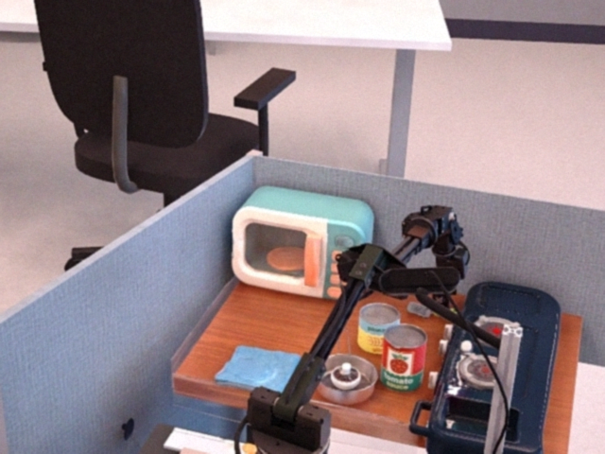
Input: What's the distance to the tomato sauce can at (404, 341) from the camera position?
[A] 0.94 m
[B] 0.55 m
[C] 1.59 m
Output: C
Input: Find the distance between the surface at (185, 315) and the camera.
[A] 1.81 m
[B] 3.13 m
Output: A
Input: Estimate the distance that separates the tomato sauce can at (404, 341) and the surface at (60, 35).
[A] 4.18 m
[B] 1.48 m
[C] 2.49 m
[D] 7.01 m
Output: B
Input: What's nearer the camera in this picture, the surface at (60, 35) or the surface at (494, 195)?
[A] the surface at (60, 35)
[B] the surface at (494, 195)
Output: B
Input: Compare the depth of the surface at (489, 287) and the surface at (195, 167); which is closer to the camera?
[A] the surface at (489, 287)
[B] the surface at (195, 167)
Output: A
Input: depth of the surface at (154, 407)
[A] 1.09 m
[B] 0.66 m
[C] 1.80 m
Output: C
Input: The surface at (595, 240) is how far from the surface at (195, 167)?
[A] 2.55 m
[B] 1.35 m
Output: B
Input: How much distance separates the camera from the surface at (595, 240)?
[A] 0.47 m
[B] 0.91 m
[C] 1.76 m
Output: C
